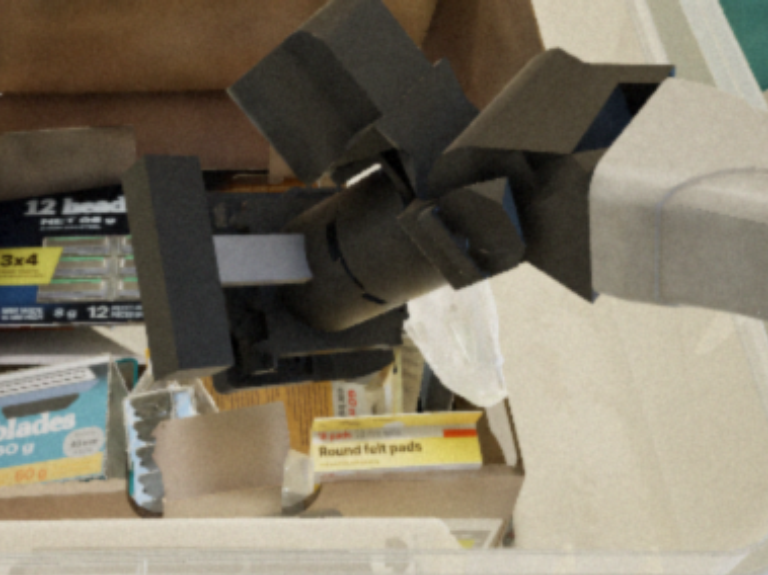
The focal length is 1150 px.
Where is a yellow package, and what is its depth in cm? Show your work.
Pixel: (396, 452)
Edge pixels: (310, 456), (479, 447)
Size in pixels = √((479 − 310)² + (456 − 447)²) = 169 px
Physical size ≈ 8.1 cm
Depth = focal length × physical size / size in pixels = 1150 × 8.1 / 169 = 55.1 cm
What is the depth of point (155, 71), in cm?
73.9
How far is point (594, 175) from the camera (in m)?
0.365
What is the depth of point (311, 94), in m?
0.435
